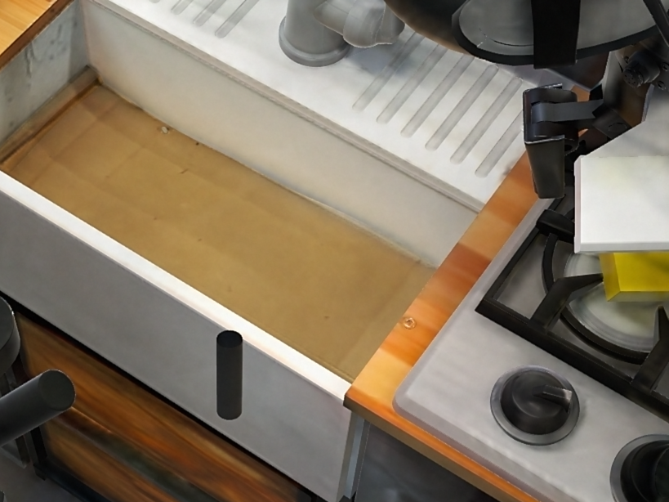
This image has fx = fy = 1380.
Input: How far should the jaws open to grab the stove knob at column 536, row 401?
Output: 3.9 centimetres
